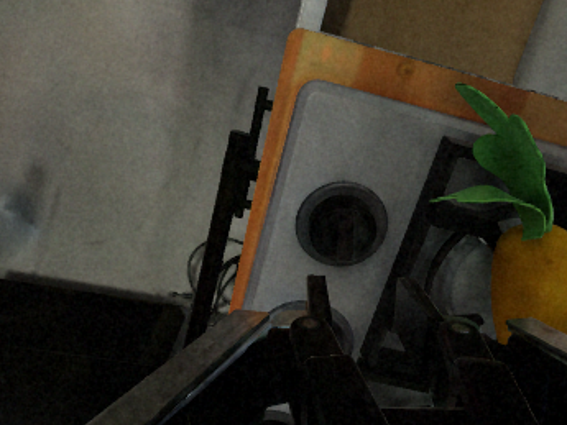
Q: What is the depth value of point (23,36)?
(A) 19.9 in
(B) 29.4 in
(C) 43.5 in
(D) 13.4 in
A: B
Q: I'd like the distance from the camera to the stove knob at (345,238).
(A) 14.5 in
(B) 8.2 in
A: B
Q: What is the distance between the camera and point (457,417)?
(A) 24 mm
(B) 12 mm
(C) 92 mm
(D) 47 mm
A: C
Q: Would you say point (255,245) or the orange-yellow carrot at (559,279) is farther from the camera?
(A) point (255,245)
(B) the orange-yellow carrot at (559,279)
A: A
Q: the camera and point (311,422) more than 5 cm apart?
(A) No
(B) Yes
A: B
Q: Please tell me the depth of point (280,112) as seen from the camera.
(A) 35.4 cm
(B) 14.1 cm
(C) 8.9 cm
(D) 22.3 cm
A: D
